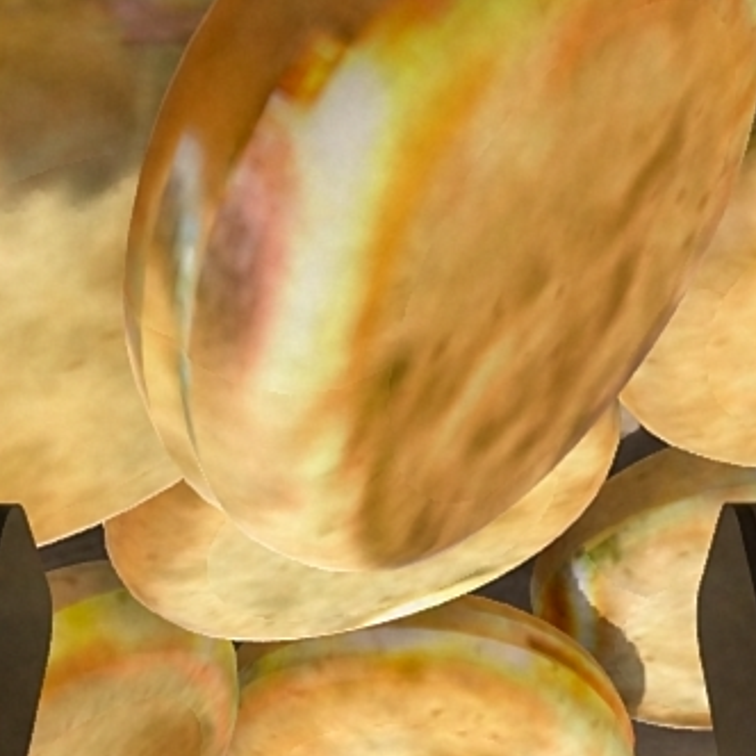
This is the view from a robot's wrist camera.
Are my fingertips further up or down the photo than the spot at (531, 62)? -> down
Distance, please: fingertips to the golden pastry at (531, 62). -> 4.9 cm
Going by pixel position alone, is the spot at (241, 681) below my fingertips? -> yes
